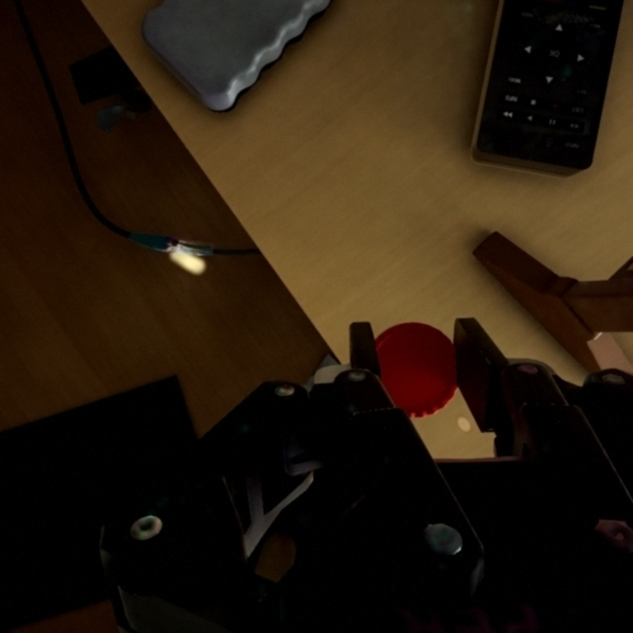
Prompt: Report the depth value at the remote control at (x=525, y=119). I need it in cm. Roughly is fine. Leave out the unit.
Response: 23

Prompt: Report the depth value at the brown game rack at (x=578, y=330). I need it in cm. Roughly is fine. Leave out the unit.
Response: 23

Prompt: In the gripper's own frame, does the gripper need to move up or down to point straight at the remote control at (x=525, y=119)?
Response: up

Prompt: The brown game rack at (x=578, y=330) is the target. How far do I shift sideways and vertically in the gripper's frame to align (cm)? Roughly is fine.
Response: 9 to the right; 2 down

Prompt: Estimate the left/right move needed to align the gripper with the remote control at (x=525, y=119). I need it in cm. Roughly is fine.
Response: 6 to the right

